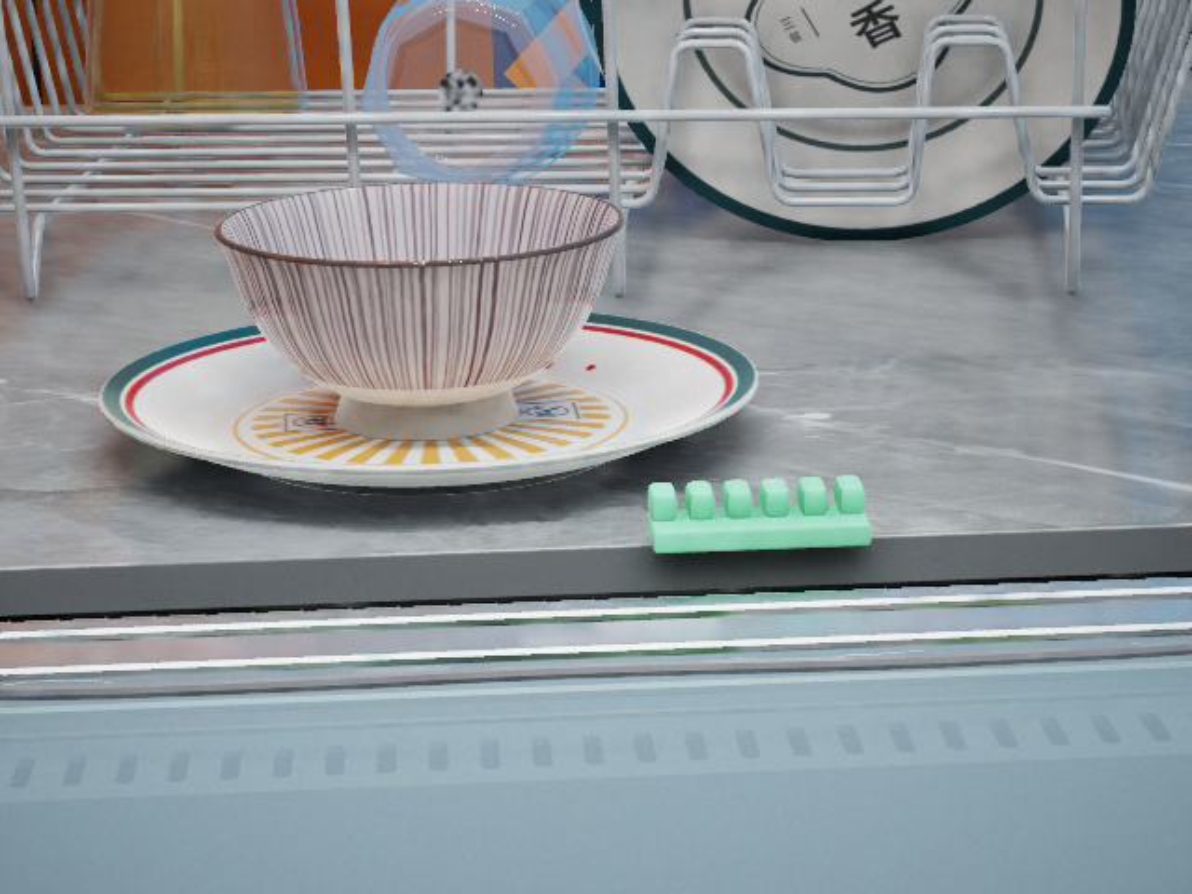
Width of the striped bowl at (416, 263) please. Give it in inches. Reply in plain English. Probably around 3.6 inches.
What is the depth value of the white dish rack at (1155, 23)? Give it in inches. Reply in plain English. It's roughly 49.5 inches from the lens.
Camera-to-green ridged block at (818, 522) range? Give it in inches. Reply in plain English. 35.2 inches from the camera.
